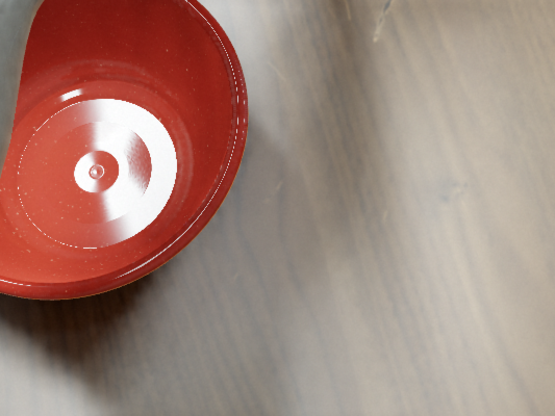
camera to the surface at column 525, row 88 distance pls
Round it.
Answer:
34 inches.
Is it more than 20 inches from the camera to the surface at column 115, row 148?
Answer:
Yep.
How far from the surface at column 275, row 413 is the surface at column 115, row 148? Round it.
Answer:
6 inches.
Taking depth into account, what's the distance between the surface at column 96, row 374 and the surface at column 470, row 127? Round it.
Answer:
8 inches.
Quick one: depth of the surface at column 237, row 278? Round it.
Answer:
34 inches.
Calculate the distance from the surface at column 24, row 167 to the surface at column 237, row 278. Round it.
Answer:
5 inches.
